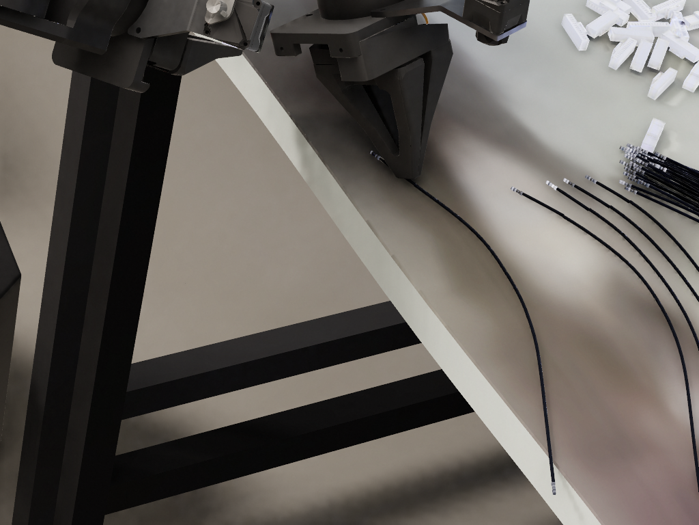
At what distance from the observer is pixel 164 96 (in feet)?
4.841

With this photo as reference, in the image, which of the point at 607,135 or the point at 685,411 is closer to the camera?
the point at 685,411

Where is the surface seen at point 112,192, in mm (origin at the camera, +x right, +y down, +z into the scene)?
(-172, -51, 1541)

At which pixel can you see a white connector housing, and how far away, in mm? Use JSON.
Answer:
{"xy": [650, 140], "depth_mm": 1264}

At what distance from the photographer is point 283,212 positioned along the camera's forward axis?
7.623 feet

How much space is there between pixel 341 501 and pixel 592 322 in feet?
2.999

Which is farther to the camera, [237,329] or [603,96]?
[237,329]

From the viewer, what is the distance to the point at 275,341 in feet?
6.271

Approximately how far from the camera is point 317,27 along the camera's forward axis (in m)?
1.139

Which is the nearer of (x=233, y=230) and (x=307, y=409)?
(x=307, y=409)

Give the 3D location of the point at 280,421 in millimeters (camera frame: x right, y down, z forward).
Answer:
(-60, 137, 1838)

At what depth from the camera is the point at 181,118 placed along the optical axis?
2.413 meters

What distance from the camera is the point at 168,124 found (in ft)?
4.910

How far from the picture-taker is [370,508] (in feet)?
6.632

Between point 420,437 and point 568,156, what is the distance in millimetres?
893

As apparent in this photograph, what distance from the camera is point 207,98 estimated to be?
2451 millimetres

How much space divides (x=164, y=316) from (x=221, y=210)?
0.608 feet

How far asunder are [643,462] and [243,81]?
0.357 meters
